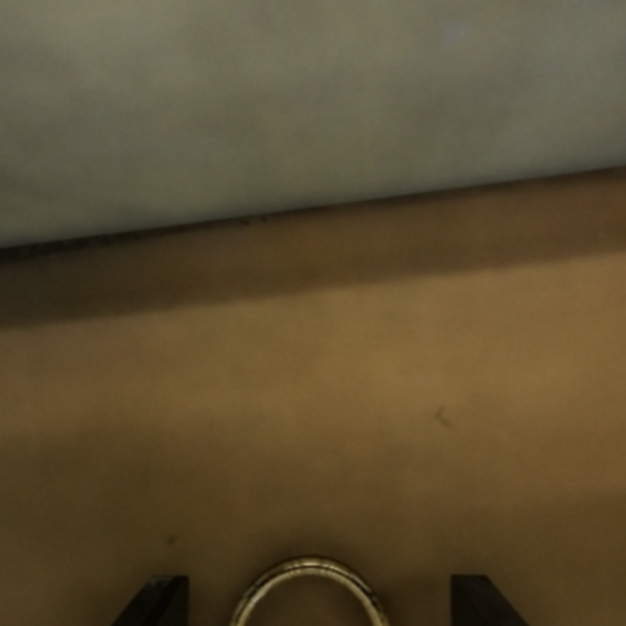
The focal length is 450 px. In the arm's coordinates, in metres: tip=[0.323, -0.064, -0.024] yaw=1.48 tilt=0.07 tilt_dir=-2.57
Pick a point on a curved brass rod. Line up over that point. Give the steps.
Curved brass rod: at (364, 596)
Where the gripper would land: (319, 598)
Error right in the picture ≈ 0.010 m
Error up in the picture ≈ 0.002 m
Picture right, in the arm's axes = (cos(yaw), sin(yaw)) = (cos(1.48), sin(1.48)) = (0.091, 0.996)
Picture up, in the arm's axes = (-sin(yaw), cos(yaw)) = (-0.996, 0.091)
Move = error right * picture right + error up * picture up = 0.010 * (0.091, 0.996) + 0.002 * (-0.996, 0.091) = (-0.001, 0.010) m
Target = tip + move = (0.323, -0.064) + (-0.001, 0.010) = (0.322, -0.054) m
Length of the move = sqrt((-0.001)^2 + 0.010^2) = 0.010 m
Lined up already (within 0.02 m)? 0.010 < 0.02, so yes
